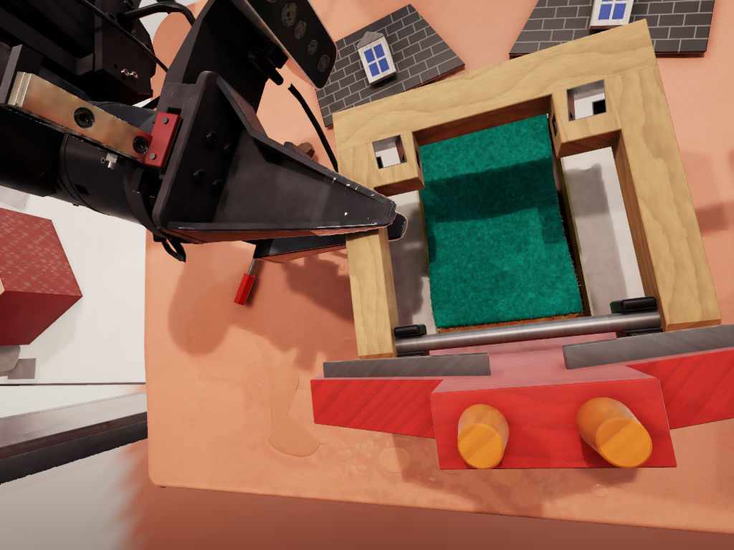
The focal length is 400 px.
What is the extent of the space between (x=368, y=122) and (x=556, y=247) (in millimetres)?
105

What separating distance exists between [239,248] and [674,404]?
32.5cm

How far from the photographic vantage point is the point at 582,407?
0.07 metres

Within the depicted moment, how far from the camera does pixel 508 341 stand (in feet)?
0.46

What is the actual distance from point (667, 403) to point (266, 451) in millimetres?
302

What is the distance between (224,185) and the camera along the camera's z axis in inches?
6.47

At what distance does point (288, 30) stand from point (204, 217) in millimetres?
98

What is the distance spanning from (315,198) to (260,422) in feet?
0.78

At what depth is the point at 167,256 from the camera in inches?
14.79

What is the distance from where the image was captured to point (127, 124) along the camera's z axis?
0.441 ft

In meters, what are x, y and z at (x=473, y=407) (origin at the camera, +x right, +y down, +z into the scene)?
(0.019, 0.024, 0.073)

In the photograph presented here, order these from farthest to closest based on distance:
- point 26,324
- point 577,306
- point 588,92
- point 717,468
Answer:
point 26,324 > point 717,468 > point 588,92 > point 577,306

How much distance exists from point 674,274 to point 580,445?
0.275 feet

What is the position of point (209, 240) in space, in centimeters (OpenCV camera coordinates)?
(-6.4, -1.4, 16.2)

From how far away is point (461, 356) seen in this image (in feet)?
0.32

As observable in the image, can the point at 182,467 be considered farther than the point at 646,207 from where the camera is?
Yes

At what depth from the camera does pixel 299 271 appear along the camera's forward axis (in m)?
0.33

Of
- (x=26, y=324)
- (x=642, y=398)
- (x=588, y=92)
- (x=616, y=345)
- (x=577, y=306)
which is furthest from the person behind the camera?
(x=26, y=324)

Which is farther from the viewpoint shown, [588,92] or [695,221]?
[588,92]

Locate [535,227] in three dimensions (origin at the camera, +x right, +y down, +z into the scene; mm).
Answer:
(81, -23, 192)

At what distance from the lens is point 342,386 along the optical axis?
120 millimetres

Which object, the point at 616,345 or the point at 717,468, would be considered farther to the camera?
the point at 717,468

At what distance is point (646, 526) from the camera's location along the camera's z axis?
239 millimetres
